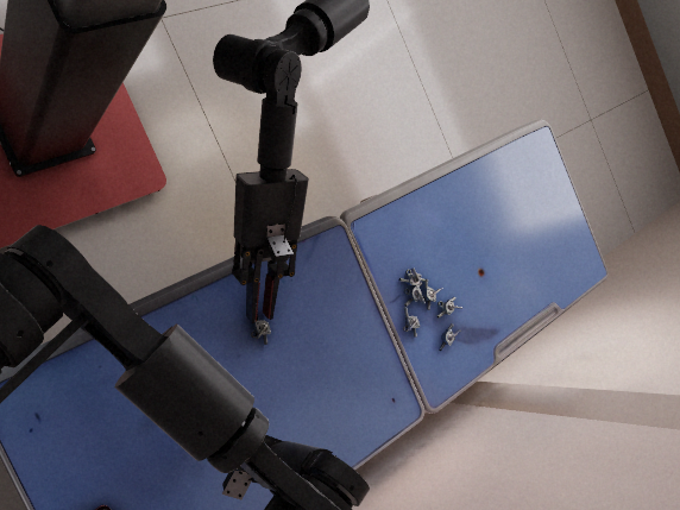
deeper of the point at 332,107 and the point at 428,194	the point at 332,107
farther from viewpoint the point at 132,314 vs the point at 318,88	the point at 318,88
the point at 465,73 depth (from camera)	2.31 meters
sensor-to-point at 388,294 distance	1.12 meters
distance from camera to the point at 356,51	2.07 meters
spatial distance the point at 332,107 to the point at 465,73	0.61 meters
